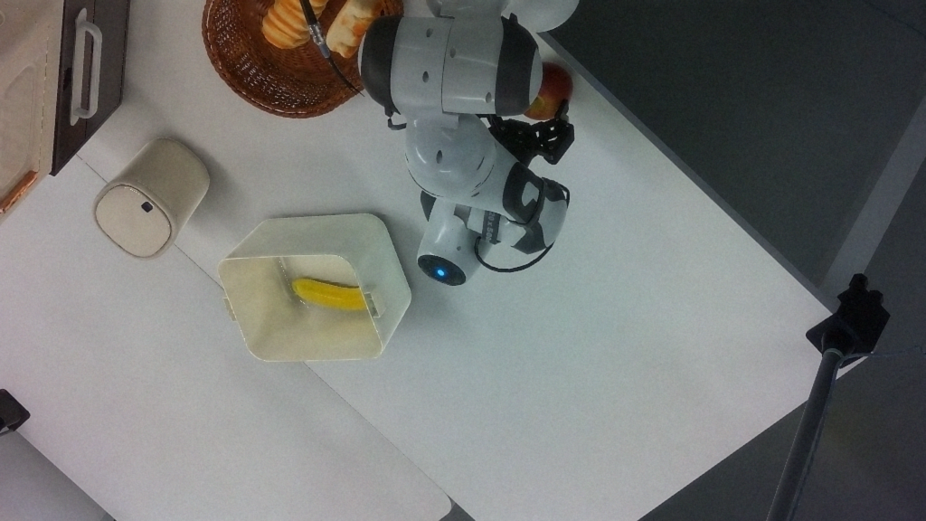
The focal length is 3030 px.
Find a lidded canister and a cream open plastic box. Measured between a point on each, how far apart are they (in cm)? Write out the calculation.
Lidded canister: pixel (156, 181), depth ≈ 453.4 cm
Cream open plastic box: pixel (328, 260), depth ≈ 462.5 cm
Gap in the image plane ≈ 27.9 cm
Depth gap = 462.5 - 453.4 = 9.1 cm
Total distance = √(gap in the image plane² + depth gap²) = √(27.9² + 9.1²) = 29.3 cm
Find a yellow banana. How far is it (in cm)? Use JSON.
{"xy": [308, 288], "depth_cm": 463.9}
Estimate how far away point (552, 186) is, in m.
3.933
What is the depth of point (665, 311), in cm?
441.6
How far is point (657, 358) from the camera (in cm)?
447.4
